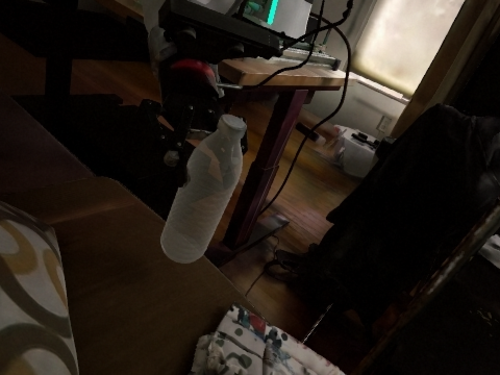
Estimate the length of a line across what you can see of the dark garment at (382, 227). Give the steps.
Physical size ≈ 79.1 cm
Endpoints: (317, 307), (476, 116)
Size in pixels = √((476 − 317)² + (307 − 116)²) = 249 px
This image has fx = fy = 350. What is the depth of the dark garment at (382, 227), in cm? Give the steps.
Depth = focal length × physical size / size in pixels = 350 × 79.1 / 249 = 111.2 cm
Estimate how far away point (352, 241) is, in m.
1.311
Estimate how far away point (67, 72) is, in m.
1.549
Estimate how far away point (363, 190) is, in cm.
125.5
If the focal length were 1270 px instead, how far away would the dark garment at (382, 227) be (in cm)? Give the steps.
Depth = focal length × physical size / size in pixels = 1270 × 79.1 / 249 = 403.4 cm
